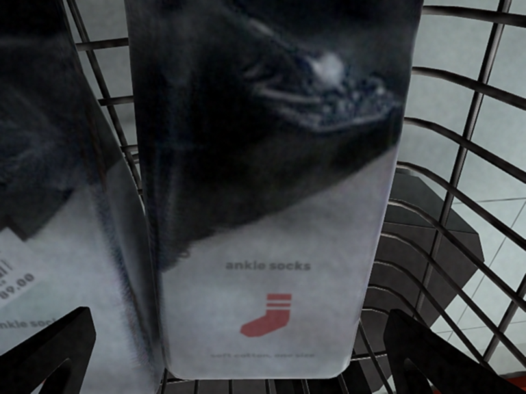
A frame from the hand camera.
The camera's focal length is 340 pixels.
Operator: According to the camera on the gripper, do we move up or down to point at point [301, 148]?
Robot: up
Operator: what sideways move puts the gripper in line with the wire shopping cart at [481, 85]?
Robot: 0.084 meters right
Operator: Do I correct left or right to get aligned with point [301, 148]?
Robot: right
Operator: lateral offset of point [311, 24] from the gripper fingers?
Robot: 0.023 meters right
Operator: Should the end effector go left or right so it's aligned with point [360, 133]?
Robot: right
